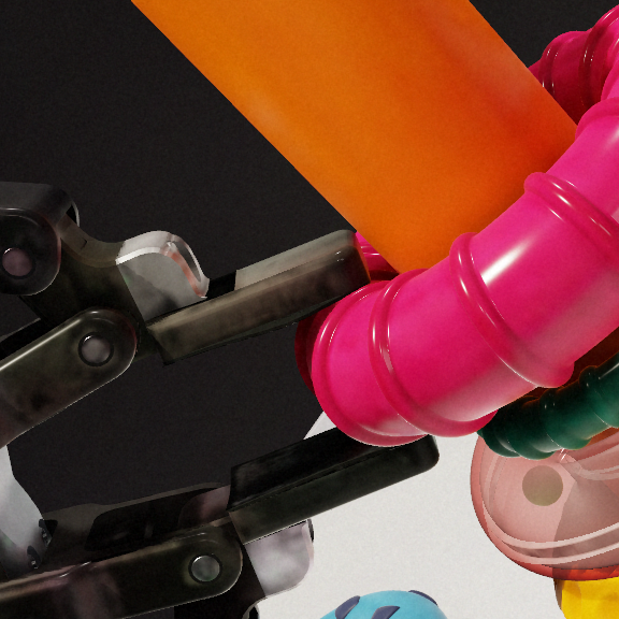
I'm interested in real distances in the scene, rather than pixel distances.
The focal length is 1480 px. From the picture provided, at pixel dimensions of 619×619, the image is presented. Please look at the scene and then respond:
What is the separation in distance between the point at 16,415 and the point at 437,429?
0.230 ft

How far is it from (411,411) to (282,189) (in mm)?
1479

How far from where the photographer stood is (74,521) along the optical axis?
0.272 metres

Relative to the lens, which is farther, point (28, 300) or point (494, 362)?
point (28, 300)

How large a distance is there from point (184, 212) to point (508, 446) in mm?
1394

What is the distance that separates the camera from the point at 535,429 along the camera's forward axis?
24.0cm

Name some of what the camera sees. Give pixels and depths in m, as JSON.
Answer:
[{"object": "stacking toy post", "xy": [331, 11], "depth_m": 0.224}]

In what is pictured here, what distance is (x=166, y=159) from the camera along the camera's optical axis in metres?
1.632

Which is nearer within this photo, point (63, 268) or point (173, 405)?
point (63, 268)

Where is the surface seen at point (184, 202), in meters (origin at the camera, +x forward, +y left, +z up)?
(1.629, 0.136, 0.117)

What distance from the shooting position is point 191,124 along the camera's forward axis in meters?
1.658

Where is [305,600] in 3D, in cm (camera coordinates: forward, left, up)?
(56.5, 0.1, -11.1)

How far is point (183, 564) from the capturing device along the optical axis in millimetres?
251

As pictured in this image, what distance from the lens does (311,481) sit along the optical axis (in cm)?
25.1

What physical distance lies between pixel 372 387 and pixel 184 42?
0.203 feet

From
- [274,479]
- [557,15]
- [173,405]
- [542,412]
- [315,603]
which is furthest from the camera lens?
[557,15]

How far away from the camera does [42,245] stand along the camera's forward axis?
238mm

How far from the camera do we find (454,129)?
229 millimetres
